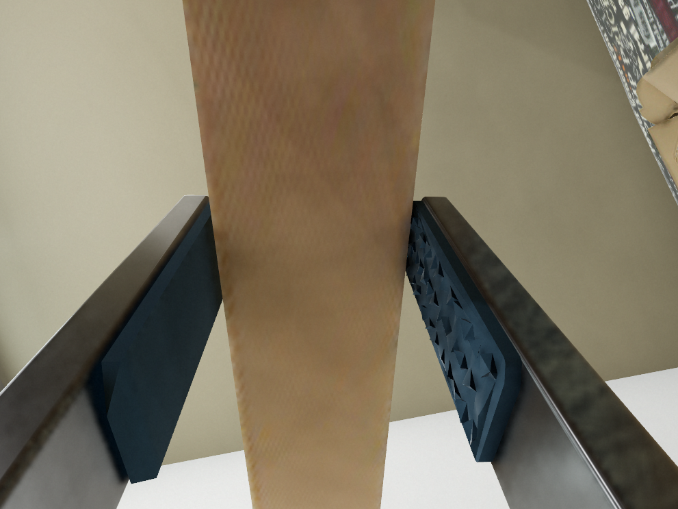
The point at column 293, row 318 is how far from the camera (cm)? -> Approximately 9.0cm.
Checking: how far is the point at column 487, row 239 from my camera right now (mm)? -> About 727mm.
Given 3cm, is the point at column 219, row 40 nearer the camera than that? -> No
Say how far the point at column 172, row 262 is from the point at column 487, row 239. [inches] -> Somewhere around 28.6in.
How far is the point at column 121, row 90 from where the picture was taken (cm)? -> Depth: 101.2cm.
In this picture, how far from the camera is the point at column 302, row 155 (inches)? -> The camera is 2.9in from the point at column 302, row 155.
